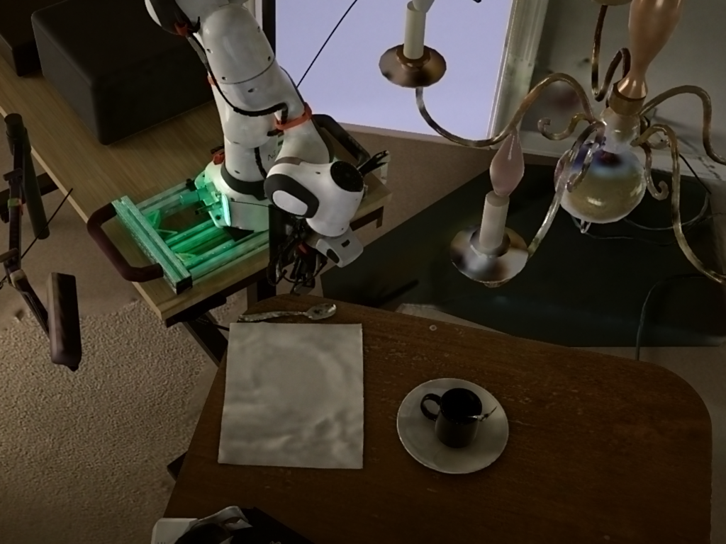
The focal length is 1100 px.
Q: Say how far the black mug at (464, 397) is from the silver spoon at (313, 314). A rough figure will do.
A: 40 cm
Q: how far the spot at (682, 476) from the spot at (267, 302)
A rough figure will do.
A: 92 cm
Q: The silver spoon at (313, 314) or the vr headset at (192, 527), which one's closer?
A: The vr headset
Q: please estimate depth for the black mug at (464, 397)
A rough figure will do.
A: 214 cm
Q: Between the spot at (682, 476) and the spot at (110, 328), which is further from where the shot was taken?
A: The spot at (110, 328)
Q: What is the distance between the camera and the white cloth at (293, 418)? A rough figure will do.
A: 218 cm
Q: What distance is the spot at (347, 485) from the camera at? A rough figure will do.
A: 210 cm
